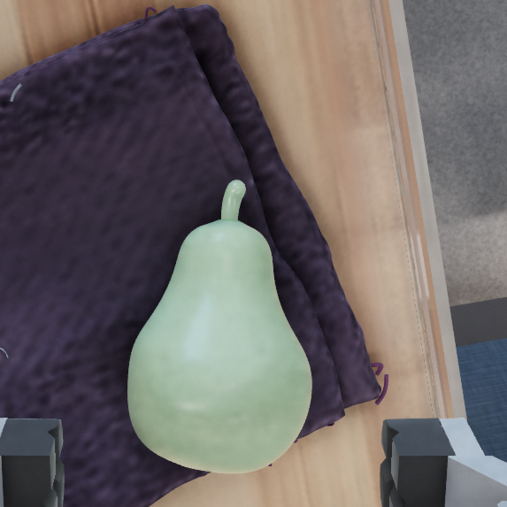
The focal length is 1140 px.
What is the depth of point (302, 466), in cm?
28.3
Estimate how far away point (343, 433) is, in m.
0.28
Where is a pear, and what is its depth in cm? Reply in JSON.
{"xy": [236, 352], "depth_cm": 22.3}
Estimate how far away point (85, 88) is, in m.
0.24
